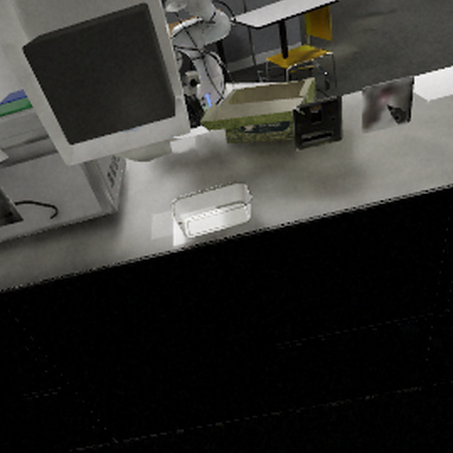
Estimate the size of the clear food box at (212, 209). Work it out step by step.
Physical size ≈ 18.3 cm
Edges: (173, 220), (252, 198)
Size in the image = √((252 - 173)² + (220 - 198)²) = 82 px
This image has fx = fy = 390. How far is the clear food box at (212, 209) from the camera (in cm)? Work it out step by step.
Depth = focal length × physical size / size in the image = 390 × 18.3 / 82 = 87.0 cm
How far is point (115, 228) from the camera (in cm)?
97.8
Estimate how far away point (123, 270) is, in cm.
86.3
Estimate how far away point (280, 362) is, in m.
1.103
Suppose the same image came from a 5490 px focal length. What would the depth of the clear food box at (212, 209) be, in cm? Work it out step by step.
Depth = focal length × physical size / size in the image = 5490 × 18.3 / 82 = 1225.2 cm
